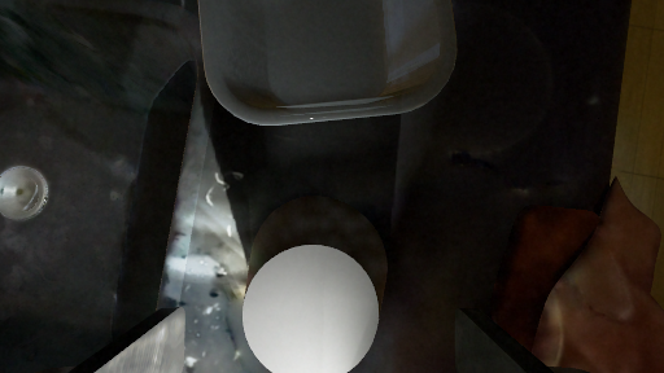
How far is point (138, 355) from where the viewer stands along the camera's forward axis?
0.225 ft

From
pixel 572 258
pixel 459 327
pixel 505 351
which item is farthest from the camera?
pixel 572 258

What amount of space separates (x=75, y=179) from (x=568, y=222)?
0.437 m

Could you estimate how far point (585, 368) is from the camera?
0.125 metres

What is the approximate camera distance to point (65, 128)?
30.2 cm

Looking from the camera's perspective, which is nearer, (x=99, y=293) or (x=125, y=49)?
(x=125, y=49)

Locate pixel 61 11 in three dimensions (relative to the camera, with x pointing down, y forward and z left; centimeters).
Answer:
(-12.5, 19.9, 19.3)

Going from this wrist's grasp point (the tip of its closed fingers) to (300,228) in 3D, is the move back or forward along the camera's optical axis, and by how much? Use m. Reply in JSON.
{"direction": "forward", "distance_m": 0.032}

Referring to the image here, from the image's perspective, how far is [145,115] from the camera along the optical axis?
0.300m

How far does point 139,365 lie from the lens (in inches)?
2.71

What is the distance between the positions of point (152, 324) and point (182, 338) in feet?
0.055

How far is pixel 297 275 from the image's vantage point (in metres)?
0.115

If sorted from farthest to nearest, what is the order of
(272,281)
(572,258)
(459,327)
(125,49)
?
1. (125,49)
2. (572,258)
3. (272,281)
4. (459,327)

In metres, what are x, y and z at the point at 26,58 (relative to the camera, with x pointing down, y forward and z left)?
(-0.118, 0.257, 0.281)

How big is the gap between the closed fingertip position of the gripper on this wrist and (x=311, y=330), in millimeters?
16

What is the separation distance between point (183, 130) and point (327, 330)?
0.271 metres

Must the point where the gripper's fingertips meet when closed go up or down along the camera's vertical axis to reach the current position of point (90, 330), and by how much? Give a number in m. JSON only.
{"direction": "down", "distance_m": 0.096}

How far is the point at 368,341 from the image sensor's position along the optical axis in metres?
0.115

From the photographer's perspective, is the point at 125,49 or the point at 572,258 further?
the point at 125,49

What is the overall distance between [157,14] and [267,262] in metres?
0.197

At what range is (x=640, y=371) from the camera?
0.121 m

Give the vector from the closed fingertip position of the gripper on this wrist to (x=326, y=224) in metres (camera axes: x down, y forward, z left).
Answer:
(-0.030, 0.037, -0.001)

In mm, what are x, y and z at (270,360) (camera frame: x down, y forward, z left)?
(70, 113, 25)

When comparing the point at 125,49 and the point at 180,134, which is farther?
the point at 180,134

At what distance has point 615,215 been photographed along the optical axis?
6.27 inches

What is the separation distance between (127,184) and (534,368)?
0.357 meters

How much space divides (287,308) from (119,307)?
11.12 inches
